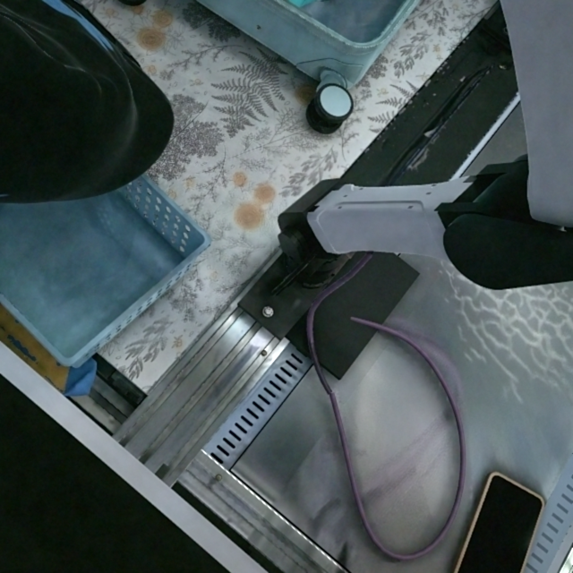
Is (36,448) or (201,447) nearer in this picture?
(201,447)

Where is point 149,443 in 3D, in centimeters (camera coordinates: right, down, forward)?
(-15.8, 18.1, 70.3)

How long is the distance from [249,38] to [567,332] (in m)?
0.620

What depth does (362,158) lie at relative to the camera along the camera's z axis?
0.872 metres

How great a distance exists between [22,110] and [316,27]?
19.31 inches

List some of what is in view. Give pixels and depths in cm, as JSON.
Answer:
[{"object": "phone", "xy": [486, 534], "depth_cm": 72.1}]

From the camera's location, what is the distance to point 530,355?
2.679 ft

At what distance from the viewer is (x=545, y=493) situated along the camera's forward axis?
761 mm

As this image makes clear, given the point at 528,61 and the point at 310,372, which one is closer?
the point at 528,61

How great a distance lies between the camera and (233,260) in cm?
79.0

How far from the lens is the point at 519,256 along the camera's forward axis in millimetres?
417

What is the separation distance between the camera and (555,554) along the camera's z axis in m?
0.738

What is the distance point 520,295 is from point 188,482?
1.656 ft

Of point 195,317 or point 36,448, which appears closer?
point 195,317

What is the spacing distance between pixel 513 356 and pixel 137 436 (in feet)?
1.615

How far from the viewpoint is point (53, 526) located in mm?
1335

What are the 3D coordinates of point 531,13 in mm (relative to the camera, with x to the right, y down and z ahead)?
(129, -143, 321)

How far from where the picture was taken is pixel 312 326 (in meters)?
0.751
